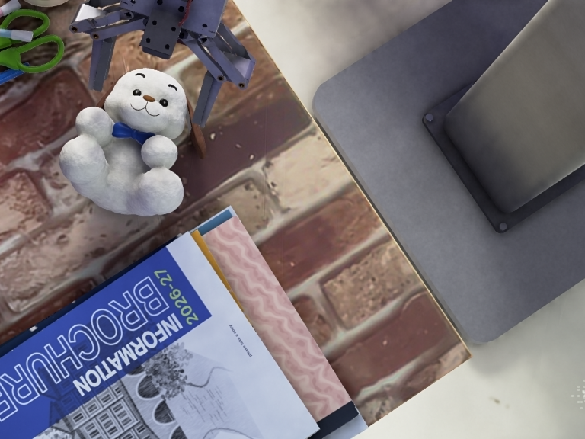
Checking: how far is point (567,295) from my camera right now? Answer in a sentence.
Looking through the camera, point (567,295) is about 2.37m away.
Distance to point (409,427) exceeds distance to point (0,182) by how much? Answer in a sentence.
Along the optical axis, point (409,427) is offset behind point (0,182) by 0.77m.
Figure out whether point (180,91) or point (421,247) is nearer the camera. Answer in a sentence.
Of the two, point (421,247) and point (180,91), the one nearest the camera is point (180,91).
Taking depth into account, what's the distance between point (529,287) and point (180,91)? Answer in a sentence.
The actual distance between point (529,287) and point (180,91) is close to 0.92m.
point (436,197) further than 4.4m from cam
True or false?
false
Camera distance of point (529,287)? Answer in a sentence.
Judging by eye, point (529,287) is 2.32m from the camera.
